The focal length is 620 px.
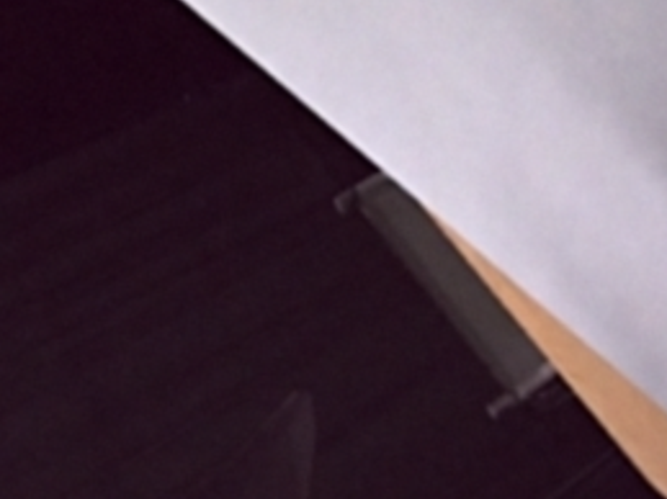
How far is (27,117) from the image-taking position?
194.0 centimetres

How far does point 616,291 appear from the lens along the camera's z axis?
165 millimetres

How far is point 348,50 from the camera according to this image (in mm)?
282

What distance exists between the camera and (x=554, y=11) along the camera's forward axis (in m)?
0.133

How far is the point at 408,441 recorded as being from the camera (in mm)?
1909

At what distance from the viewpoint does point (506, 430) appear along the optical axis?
6.248 feet

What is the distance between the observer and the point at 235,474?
0.120 m

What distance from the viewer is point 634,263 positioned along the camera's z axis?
0.149m

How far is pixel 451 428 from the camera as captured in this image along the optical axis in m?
1.912
